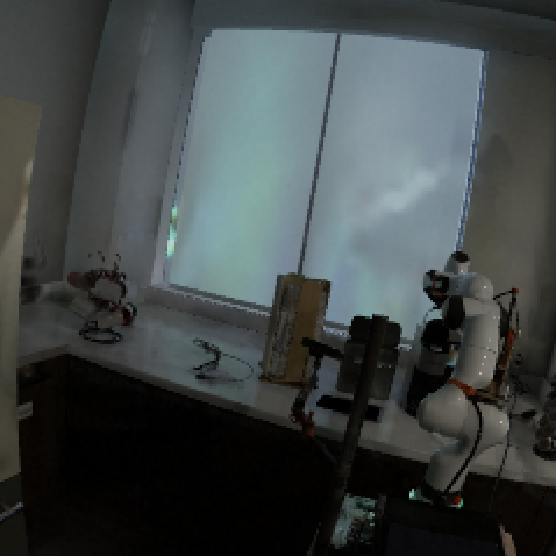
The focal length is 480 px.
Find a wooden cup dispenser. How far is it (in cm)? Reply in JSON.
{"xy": [308, 312], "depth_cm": 200.2}
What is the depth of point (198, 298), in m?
2.97
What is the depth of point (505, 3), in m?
2.17
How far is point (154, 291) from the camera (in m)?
3.06
